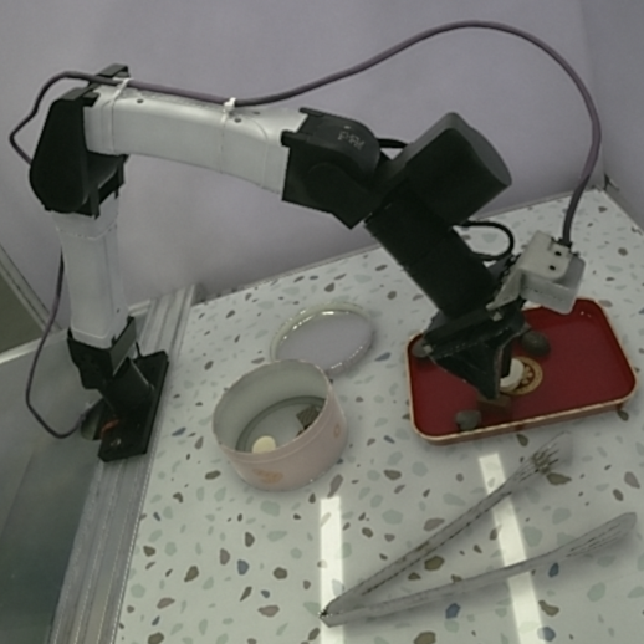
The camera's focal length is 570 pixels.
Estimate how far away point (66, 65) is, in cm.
73.8
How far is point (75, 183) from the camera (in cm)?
47.4
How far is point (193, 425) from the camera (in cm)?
72.5
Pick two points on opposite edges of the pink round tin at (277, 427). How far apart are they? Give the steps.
Real span: about 12.8 cm
Edges: (225, 454), (336, 399)
Span in the image = sqrt((336 - 225)^2 + (454 - 399)^2) = 124 px
